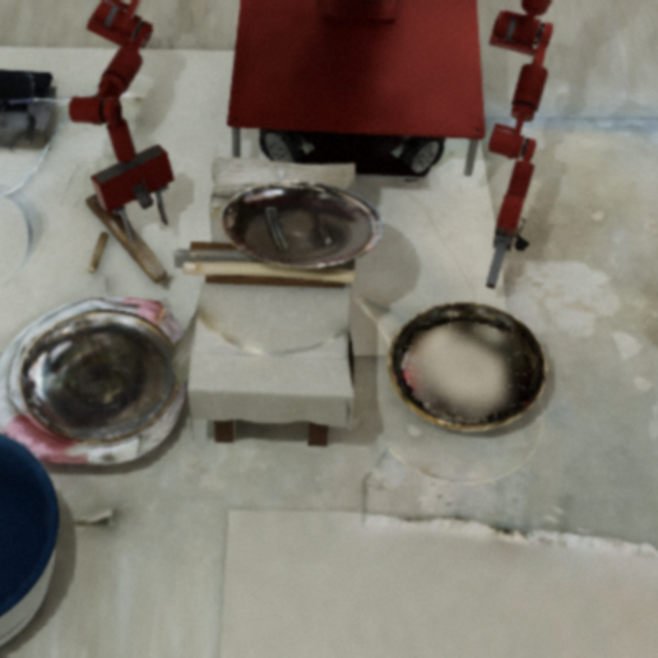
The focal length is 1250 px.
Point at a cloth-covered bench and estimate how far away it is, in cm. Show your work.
Location: (219, 357)
Endpoints: (171, 355), (353, 353)
Size in the image = sqrt((353 - 171)**2 + (355 - 353)**2) = 182 px
True size ~ 34.8 cm
Depth = focal length * true size / size in the image = 1250 * 34.8 / 182 = 239.0 cm
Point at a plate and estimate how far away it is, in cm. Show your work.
Location: (349, 219)
Endpoints: (220, 224), (383, 224)
Size in the image = 383 - 220 = 163 px
True size ~ 32.3 cm
Depth = focal length * true size / size in the image = 1250 * 32.3 / 163 = 247.7 cm
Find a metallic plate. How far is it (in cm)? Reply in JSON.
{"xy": [96, 389], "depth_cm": 255.1}
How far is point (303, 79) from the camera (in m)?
2.82
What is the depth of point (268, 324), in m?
2.42
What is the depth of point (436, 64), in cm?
285.8
